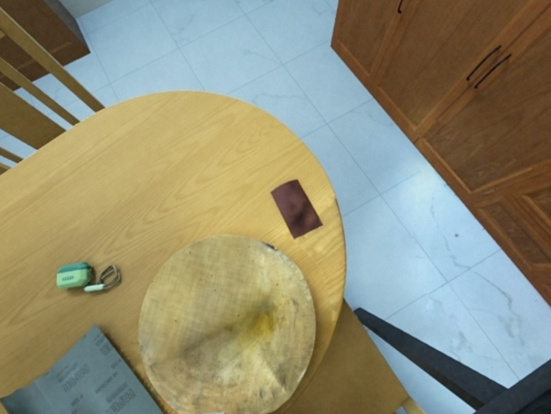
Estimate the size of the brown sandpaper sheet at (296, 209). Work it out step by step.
Actual size ≈ 11.7 cm
Opposite edges: (283, 182), (308, 232)
Apparent size = √((308 − 283)² + (232 − 182)²) = 56 px
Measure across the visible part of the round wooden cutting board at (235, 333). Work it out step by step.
Actual size ≈ 30.2 cm
Opposite edges: (145, 295), (308, 365)
Apparent size = √((308 − 145)² + (365 − 295)²) = 177 px
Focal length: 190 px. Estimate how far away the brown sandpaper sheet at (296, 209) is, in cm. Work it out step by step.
Distance = focal length × actual size ÷ apparent size = 190 × 11.7 ÷ 56 = 39.7 cm
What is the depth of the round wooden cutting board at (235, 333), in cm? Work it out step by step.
Distance = focal length × actual size ÷ apparent size = 190 × 30.2 ÷ 177 = 32.4 cm
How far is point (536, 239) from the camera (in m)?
0.91
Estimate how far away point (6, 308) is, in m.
0.40
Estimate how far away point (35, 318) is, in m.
0.39
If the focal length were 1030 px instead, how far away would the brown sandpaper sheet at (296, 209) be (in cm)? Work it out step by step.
Distance = focal length × actual size ÷ apparent size = 1030 × 11.7 ÷ 56 = 215.2 cm
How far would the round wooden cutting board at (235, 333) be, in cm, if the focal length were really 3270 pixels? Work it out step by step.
Distance = focal length × actual size ÷ apparent size = 3270 × 30.2 ÷ 177 = 557.9 cm
